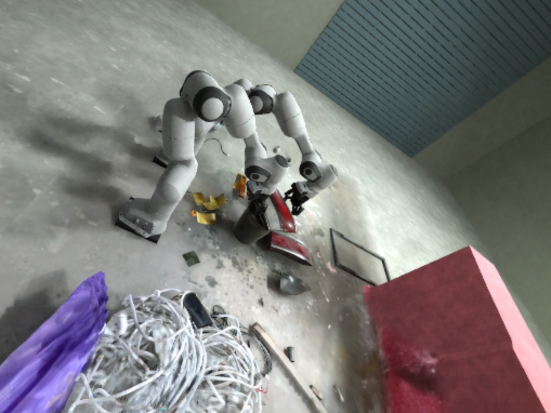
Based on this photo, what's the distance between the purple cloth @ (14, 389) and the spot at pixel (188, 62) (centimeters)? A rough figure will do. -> 266
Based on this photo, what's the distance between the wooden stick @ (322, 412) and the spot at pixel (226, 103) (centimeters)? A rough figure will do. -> 130
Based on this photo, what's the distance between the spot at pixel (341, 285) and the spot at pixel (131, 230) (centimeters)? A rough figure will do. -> 137
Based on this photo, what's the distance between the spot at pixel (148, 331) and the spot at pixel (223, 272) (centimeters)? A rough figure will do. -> 53
